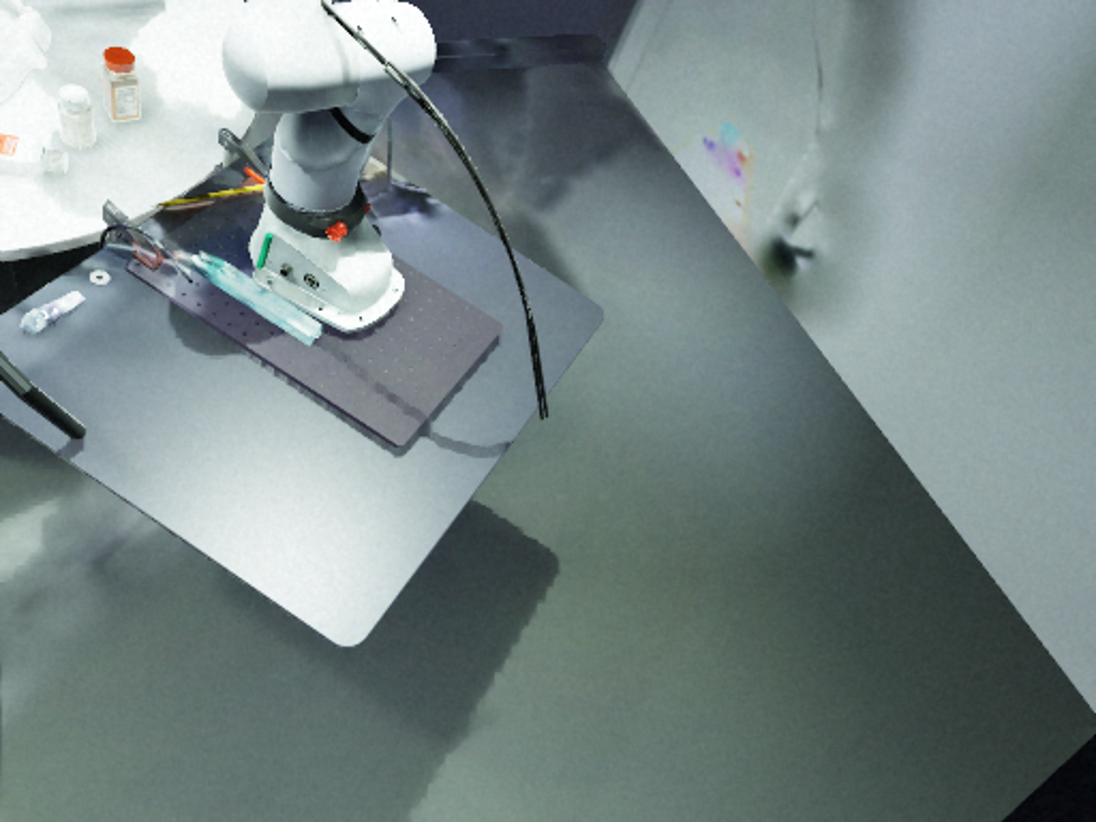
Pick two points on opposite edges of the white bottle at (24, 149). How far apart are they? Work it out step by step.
True size: about 6.2 cm
Edges: (24, 135), (24, 177)
Size in the image = 177 - 135 = 42 px
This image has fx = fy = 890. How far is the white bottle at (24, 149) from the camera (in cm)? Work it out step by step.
Distance from the camera = focal length * true size / size in the image = 890 * 6.2 / 42 = 131.4 cm
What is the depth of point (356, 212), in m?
1.169
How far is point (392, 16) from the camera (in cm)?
100.8
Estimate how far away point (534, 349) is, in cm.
114.5
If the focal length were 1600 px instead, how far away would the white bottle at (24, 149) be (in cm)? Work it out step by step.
Distance from the camera = focal length * true size / size in the image = 1600 * 6.2 / 42 = 236.2 cm
